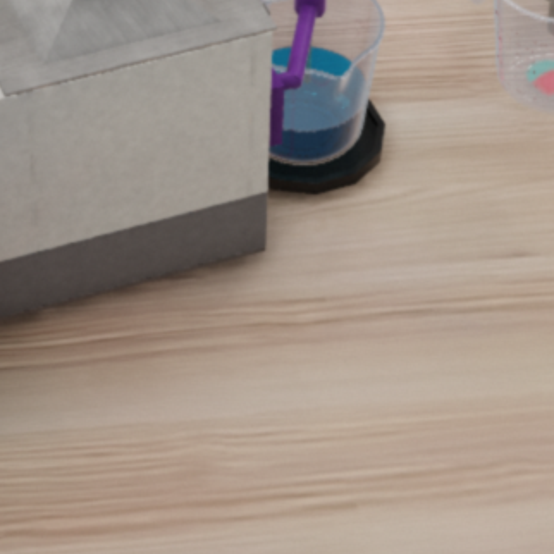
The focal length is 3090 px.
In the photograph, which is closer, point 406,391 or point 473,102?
point 406,391

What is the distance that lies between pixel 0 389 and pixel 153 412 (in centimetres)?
8.8

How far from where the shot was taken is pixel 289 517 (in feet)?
5.50

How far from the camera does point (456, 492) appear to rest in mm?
1692

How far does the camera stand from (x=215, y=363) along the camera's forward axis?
69.20 inches

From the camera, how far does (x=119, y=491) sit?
5.535 feet

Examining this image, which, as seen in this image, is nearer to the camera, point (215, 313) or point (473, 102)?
point (215, 313)

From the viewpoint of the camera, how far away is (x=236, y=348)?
1.77 m

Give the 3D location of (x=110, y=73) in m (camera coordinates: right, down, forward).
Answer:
(-0.090, -0.111, 1.676)

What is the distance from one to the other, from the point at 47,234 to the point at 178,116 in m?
0.10

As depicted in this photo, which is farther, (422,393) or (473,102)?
(473,102)

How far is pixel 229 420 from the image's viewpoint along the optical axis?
5.664 ft

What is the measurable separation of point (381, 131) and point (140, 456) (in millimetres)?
296

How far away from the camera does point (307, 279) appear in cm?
180.8

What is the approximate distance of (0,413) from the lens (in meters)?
1.73

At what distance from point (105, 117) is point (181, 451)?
189 mm

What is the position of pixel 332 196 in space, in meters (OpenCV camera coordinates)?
(0.034, -0.048, 1.860)

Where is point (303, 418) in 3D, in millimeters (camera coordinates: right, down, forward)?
(15, 79, 1729)

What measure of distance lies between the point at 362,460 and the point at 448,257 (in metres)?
0.17

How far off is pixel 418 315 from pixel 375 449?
10.9cm

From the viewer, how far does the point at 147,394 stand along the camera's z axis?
173.9cm
